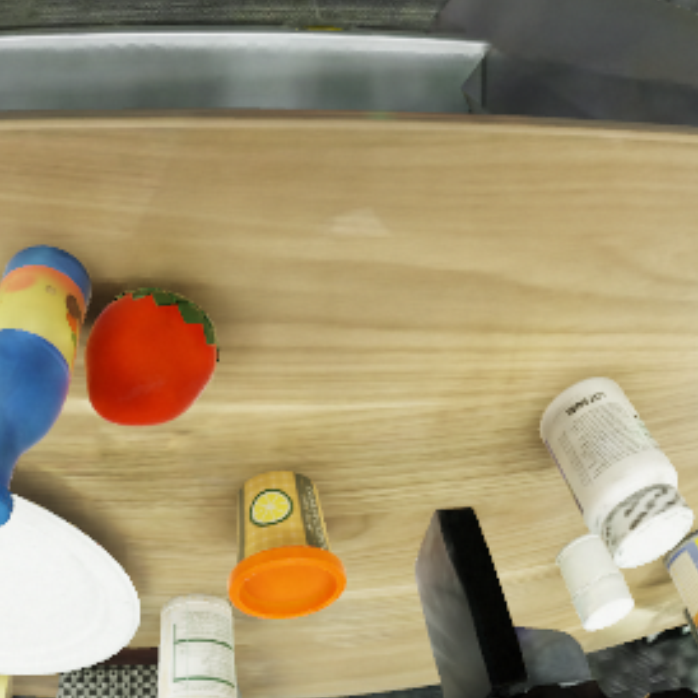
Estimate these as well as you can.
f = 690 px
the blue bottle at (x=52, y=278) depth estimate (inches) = 8
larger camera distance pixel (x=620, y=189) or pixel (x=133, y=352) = pixel (x=620, y=189)
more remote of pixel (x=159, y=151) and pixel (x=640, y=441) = pixel (x=640, y=441)
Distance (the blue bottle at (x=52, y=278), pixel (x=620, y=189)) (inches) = 9
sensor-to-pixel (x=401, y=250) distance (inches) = 10
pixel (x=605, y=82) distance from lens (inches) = 30
